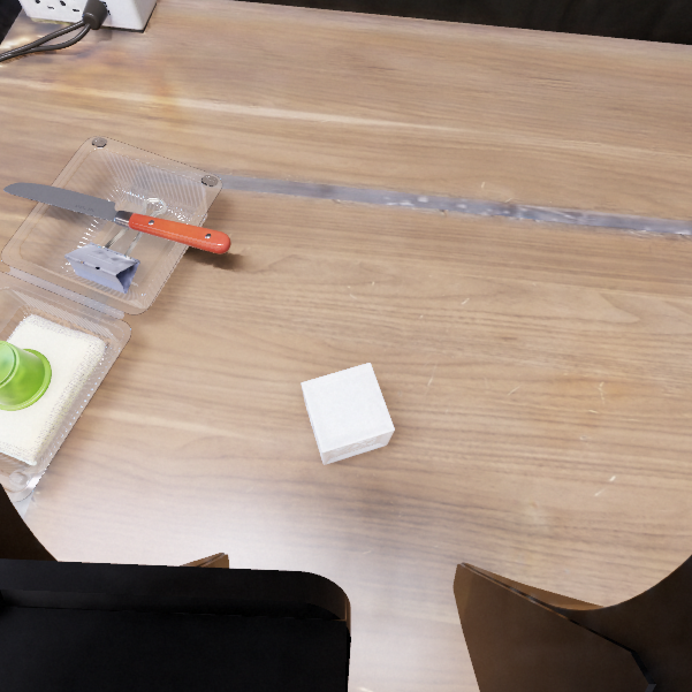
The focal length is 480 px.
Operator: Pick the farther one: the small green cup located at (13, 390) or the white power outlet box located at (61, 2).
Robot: The white power outlet box.
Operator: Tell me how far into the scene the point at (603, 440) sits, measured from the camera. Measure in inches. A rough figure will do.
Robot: 15 inches.
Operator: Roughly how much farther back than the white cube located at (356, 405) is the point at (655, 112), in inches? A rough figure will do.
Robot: 7 inches.
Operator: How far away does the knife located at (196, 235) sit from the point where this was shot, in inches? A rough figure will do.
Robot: 15 inches.
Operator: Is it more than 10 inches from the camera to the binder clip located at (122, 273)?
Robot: Yes.
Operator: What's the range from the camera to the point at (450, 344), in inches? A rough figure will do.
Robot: 16 inches.
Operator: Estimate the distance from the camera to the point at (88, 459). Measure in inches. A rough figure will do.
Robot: 14 inches.
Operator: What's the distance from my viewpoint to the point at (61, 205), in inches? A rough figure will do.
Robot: 16 inches.
